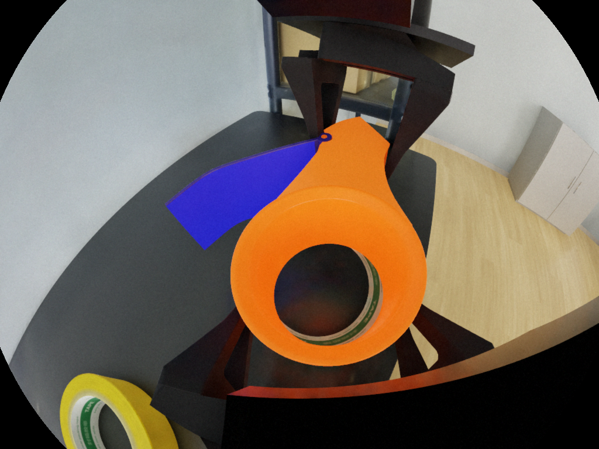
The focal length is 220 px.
Q: How far does the camera sit from pixel (450, 362), in centimeters? Digits only.
A: 6
Q: Let me know whether pixel (164, 317) is farther from the camera than 28 centimeters. Yes or no?
A: No
Q: From the camera, how far is pixel (140, 323), in centimeters? Digits only.
A: 16
Q: How far back from the lens is pixel (249, 345), in centimeters? Digits only.
A: 11
Q: Report the depth value at pixel (138, 310). I need it in centimeters. Digits only.
A: 17
